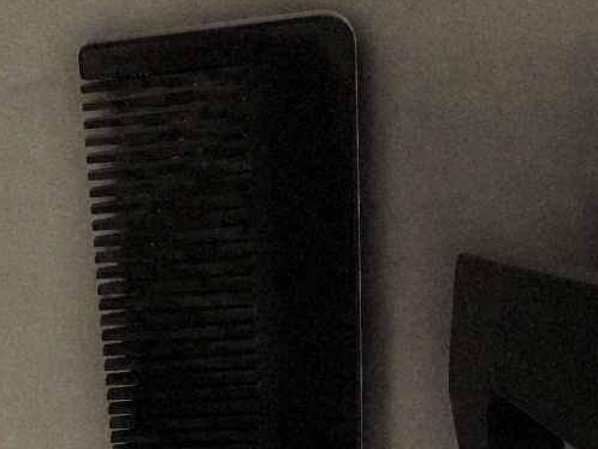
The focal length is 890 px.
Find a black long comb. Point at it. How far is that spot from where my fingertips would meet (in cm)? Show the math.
Where the fingertips would meet: pixel (204, 333), depth ≈ 8.4 cm
Black long comb: pixel (224, 255), depth ≈ 10.0 cm
Forward = object depth - fingertip depth = 10.0 - 8.4 = 1.6 cm
Right of the fingertips ≈ 0.1 cm
Down from the fingertips ≈ -0.5 cm
Distance = sqrt(forward^2 + right^2 + down^2) = sqrt(1.6^2 + 0.1^2 + (-0.5)^2) = 1.7 cm
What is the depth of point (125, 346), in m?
0.105
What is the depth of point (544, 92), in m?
0.099
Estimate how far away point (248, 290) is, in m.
0.101
